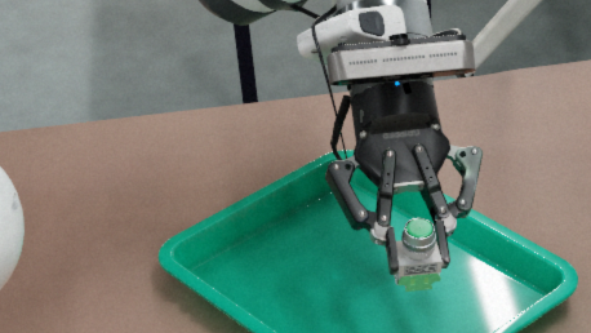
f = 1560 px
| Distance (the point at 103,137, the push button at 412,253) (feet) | 1.8 |
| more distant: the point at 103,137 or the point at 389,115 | point at 103,137 |
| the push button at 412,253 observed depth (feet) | 4.3 |
